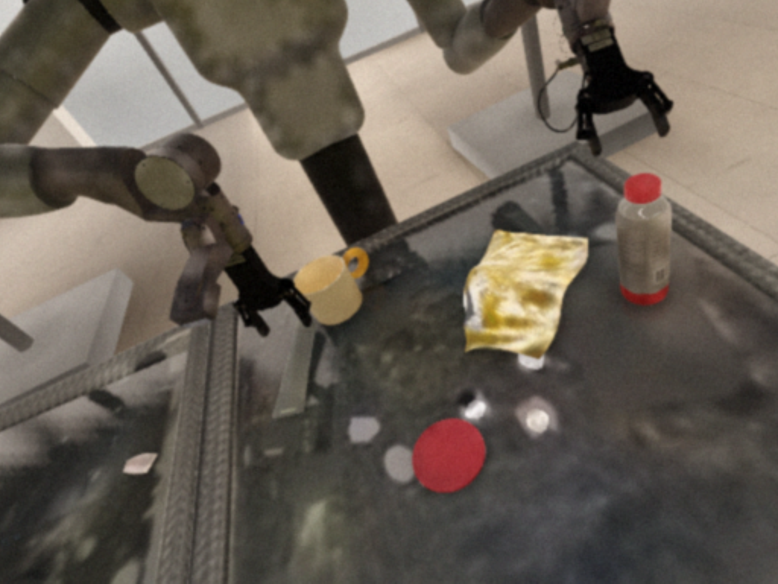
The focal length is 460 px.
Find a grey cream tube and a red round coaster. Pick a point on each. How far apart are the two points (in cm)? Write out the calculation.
Grey cream tube: pixel (300, 350), depth ≈ 71.3 cm
Red round coaster: pixel (455, 467), depth ≈ 52.4 cm
Offset in the image plane ≈ 25.6 cm
Depth offset = 71.3 - 52.4 = 18.9 cm
Straight-line distance = √(offset in the image plane² + depth offset²) = √(25.6² + 18.9²) = 31.8 cm
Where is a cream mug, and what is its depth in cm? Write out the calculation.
Position in the image: (339, 300)
Opposite edges: (322, 256), (356, 311)
Apparent size = √((356 - 322)² + (311 - 256)²) = 65 px
Real size ≈ 11.2 cm
Depth = focal length × real size / apparent size = 460 × 11.2 / 65 = 79.3 cm
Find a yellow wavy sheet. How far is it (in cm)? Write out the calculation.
Position in the image: (497, 320)
Opposite edges: (465, 287), (562, 298)
Apparent size = √((562 - 465)² + (298 - 287)²) = 98 px
Real size ≈ 14.8 cm
Depth = focal length × real size / apparent size = 460 × 14.8 / 98 = 69.5 cm
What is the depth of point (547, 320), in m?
0.627
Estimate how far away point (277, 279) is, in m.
0.660
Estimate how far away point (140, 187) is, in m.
0.522
